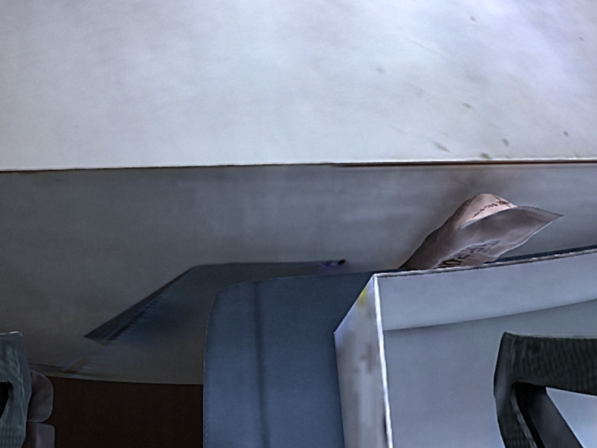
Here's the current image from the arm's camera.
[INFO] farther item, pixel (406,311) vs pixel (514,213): Pixel (406,311).
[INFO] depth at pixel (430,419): 30.7 centimeters.
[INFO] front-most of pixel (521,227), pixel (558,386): Pixel (558,386).
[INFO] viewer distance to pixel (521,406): 8.1 centimeters.
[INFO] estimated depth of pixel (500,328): 34.0 centimeters.
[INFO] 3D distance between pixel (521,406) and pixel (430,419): 25.2 centimeters.
